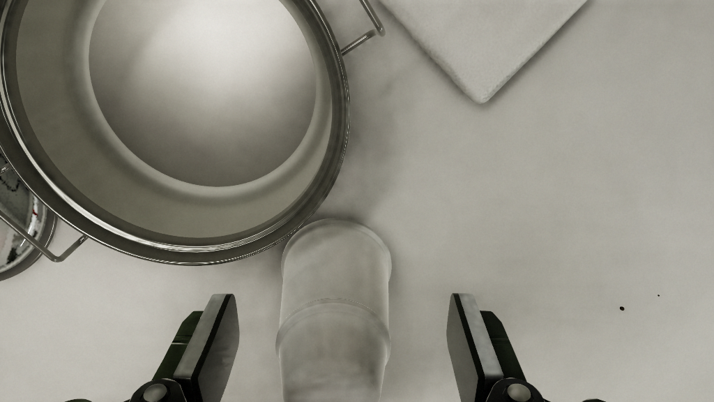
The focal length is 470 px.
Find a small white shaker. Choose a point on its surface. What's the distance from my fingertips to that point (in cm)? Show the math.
Where the fingertips would meet: at (343, 301), depth ~ 16.4 cm
Small white shaker: at (310, 354), depth ~ 13.1 cm
Ahead = object depth - fingertip depth = 13.1 - 16.4 = -3.3 cm
Right of the fingertips ~ -0.8 cm
Down from the fingertips ~ 0.8 cm
Distance = sqrt(ahead**2 + right**2 + down**2) = sqrt((-3.3)**2 + (-0.8)**2 + 0.8**2) = 3.5 cm
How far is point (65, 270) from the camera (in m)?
0.192
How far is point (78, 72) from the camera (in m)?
0.157
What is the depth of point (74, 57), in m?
0.154
